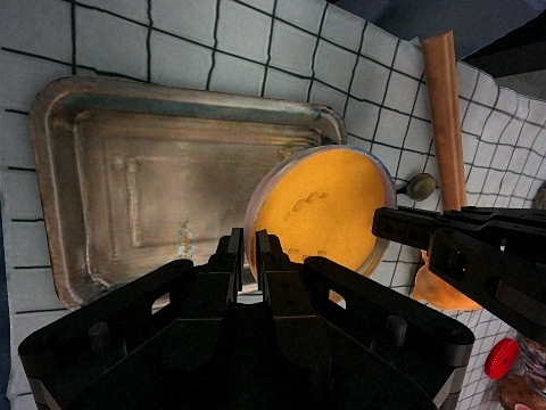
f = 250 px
the wooden rolling pin at 431,51 distance to camera - 0.277 m.
the dark spoon at 413,190 camera range - 0.337 m.
the dark spoon at 413,190 to the red round disc at 504,362 dist - 0.528 m.
